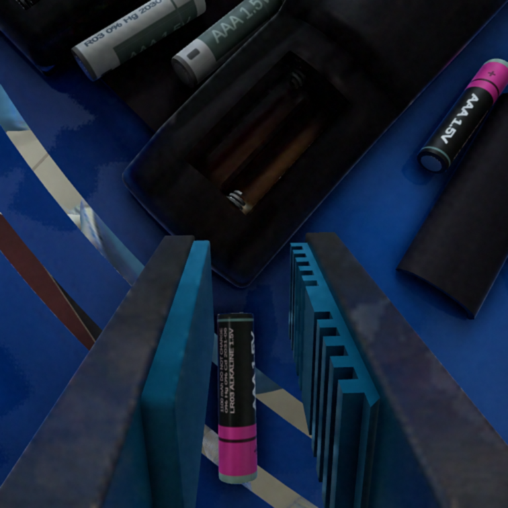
Am I to the right of the battery located at (109, 53), meaning I should slide left? Yes or no?
Yes.
Am I to the right of the spot at pixel (167, 3), meaning I should slide left? Yes or no?
Yes.
Am I to the right of the spot at pixel (162, 27), meaning I should slide left? Yes or no?
Yes.
Compute the distance from the fingertips to the spot at pixel (262, 243). Report lengths in centimetres. A rough figure will do.
3
how far ahead of the gripper tips is the battery located at (109, 53) along its axis
Report lengths in centimetres. A rough figure will do.
6
To aim straight at the battery located at (109, 53), how far up or down in the end effector's frame should the gripper travel? Report lengths in centimetres. A rough figure will do. Use signs: + is down.
-5
